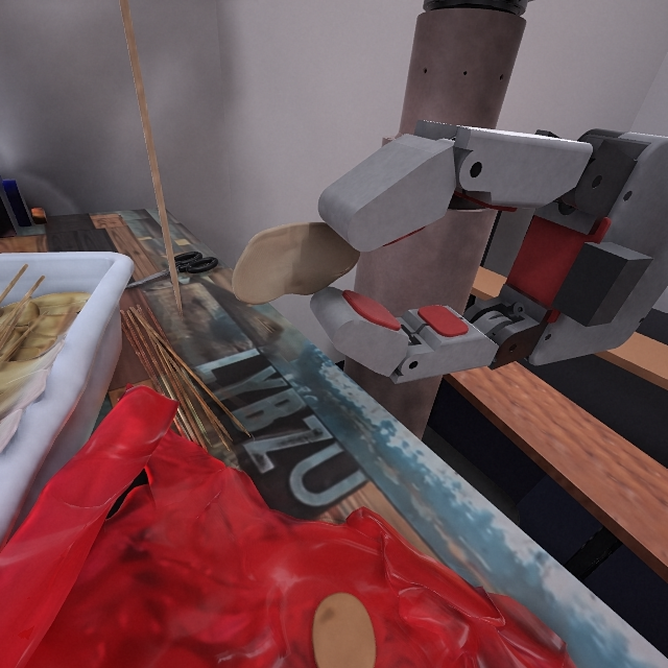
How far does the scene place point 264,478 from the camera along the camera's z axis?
251mm

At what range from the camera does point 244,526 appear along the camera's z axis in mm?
217

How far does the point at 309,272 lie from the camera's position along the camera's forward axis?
0.175m

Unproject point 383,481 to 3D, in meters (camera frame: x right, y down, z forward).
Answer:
(0.037, 0.109, 0.257)

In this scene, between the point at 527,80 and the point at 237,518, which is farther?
the point at 527,80

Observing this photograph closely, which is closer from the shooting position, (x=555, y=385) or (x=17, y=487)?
(x=17, y=487)

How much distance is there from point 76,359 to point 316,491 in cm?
17.5

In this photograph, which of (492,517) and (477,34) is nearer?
(492,517)

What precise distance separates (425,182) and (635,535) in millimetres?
696

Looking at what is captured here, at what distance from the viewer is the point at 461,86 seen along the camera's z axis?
1.048ft

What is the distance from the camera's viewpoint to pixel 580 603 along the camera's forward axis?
20.2 cm

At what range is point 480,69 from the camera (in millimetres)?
312

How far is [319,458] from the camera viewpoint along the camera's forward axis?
0.269 m

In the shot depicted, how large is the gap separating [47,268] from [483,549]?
0.419 metres

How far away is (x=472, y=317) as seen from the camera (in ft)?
0.784

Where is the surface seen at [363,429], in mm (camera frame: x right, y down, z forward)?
(25, 82, 297)

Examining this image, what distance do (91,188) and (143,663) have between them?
0.814 metres
